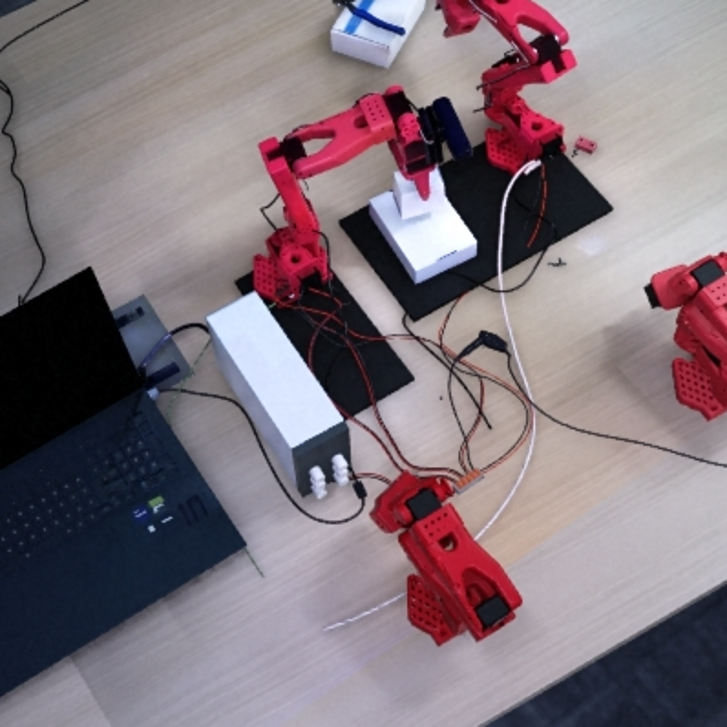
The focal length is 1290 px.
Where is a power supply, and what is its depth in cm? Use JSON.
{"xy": [267, 400], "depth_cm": 153.0}
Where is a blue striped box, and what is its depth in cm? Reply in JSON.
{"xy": [404, 8], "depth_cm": 192.0}
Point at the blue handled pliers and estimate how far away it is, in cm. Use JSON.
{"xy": [400, 31], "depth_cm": 188.7}
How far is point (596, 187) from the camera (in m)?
1.78
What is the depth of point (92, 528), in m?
1.60
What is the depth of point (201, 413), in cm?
168.5
